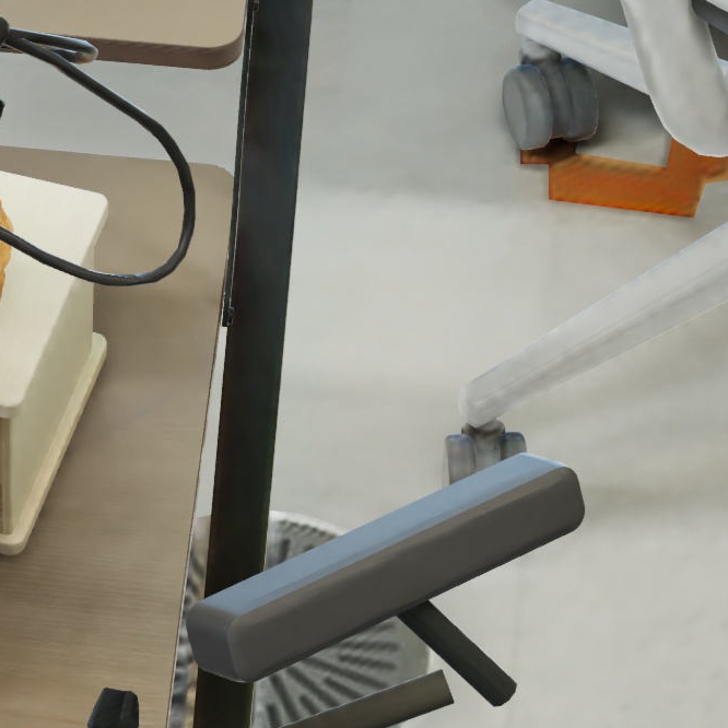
Input: What distance separates pixel <248, 707> from the camera? Answer in m.
Output: 2.79 m
Input: Work out how far pixel <448, 559> is from the camera's viewpoint. Answer in m.
Output: 2.08 m
Input: From the camera's point of view, how much farther is pixel <351, 212> than pixel <114, 627>? Answer in m.
Output: 1.20 m
